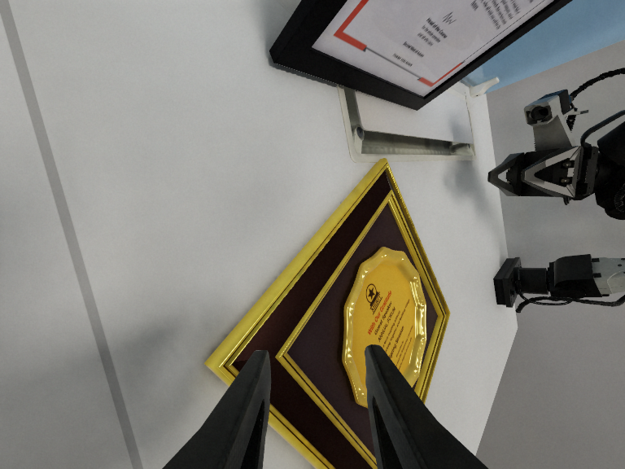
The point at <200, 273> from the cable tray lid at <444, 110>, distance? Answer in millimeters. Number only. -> 488
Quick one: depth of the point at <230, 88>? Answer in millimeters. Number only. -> 174
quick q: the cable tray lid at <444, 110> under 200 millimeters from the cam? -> No
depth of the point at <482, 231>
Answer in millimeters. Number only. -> 590
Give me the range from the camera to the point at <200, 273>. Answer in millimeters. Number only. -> 151
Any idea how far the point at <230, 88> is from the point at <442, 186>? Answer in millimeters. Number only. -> 371
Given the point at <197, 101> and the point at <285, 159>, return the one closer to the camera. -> point at <197, 101>
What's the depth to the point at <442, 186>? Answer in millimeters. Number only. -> 434
